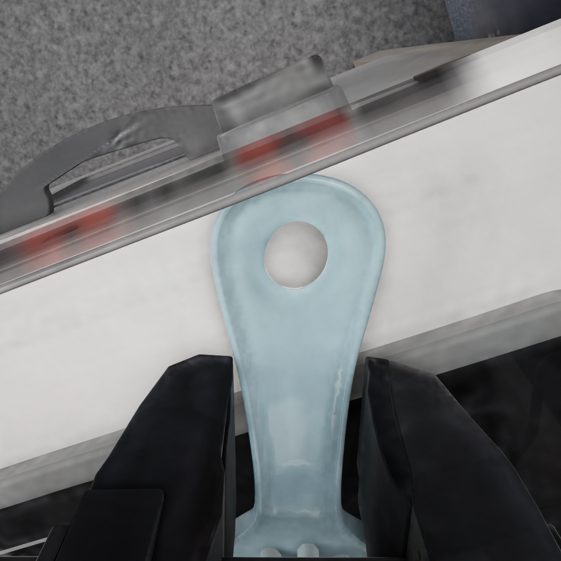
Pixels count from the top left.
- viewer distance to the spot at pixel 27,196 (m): 0.270
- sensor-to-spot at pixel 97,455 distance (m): 0.135
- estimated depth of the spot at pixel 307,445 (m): 0.107
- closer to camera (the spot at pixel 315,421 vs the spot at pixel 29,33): spot at pixel 315,421
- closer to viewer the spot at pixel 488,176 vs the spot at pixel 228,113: spot at pixel 488,176
